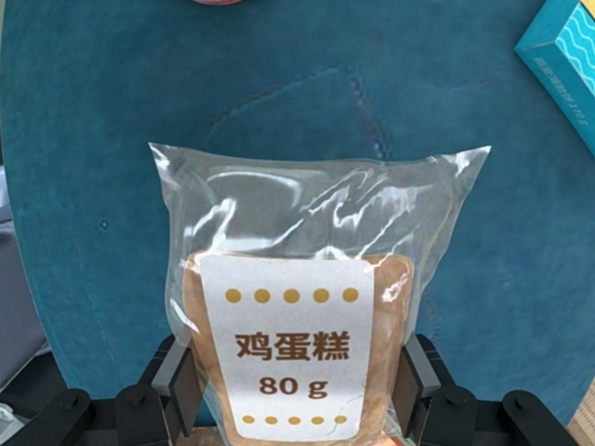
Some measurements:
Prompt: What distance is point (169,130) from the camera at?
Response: It's about 23.2cm away.

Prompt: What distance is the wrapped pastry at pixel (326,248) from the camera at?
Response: It's about 8.7cm away.

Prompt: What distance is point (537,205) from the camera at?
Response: It's about 24.1cm away.

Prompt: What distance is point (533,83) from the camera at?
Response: It's about 21.3cm away.

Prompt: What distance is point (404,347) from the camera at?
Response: It's about 9.6cm away.

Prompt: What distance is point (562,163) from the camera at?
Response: It's about 23.0cm away.

